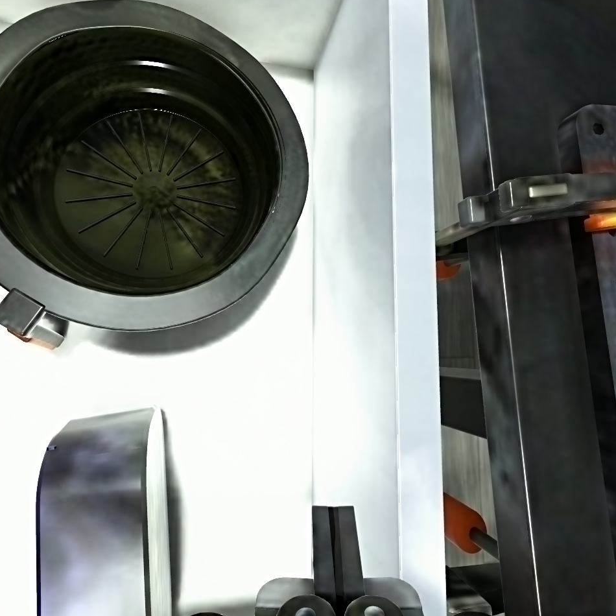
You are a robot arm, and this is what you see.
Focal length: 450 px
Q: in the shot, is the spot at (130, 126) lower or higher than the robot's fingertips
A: Higher.
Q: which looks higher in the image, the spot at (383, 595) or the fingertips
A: The fingertips.
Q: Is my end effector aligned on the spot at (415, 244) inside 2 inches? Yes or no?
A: No.
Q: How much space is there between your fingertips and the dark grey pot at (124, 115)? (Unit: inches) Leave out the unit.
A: 11.1
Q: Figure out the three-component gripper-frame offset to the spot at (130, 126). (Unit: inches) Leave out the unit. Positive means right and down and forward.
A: (-5.0, -6.5, 7.1)
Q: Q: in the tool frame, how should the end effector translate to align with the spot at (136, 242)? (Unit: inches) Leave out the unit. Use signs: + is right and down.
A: (-4.7, -3.5)
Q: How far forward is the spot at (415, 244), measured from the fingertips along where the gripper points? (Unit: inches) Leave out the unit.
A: 2.4
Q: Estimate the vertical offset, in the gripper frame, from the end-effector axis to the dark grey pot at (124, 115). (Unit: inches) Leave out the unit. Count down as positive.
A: -6.8
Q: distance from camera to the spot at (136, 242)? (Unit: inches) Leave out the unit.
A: 11.3
